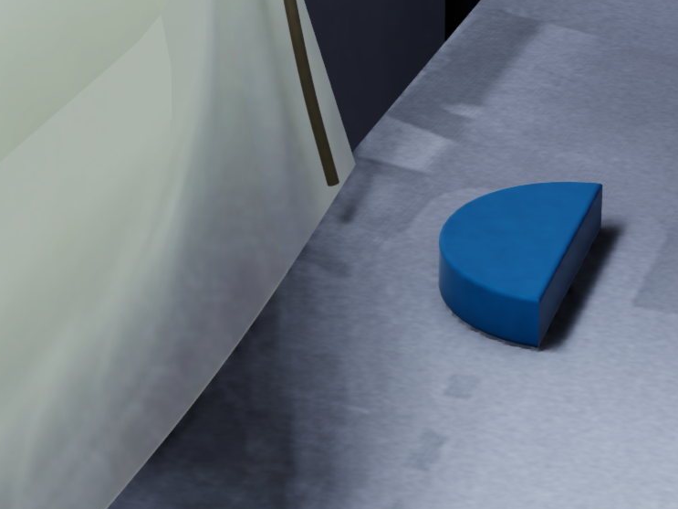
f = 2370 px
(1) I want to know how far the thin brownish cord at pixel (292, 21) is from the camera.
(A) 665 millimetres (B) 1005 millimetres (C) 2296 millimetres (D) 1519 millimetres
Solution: A
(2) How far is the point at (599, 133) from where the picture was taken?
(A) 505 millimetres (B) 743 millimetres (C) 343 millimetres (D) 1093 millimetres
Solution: B
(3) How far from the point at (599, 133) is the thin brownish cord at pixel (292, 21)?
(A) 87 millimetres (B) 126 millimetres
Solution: B
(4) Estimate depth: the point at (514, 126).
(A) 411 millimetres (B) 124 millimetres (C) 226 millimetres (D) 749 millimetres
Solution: D
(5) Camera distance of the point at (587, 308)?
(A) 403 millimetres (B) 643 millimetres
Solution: B
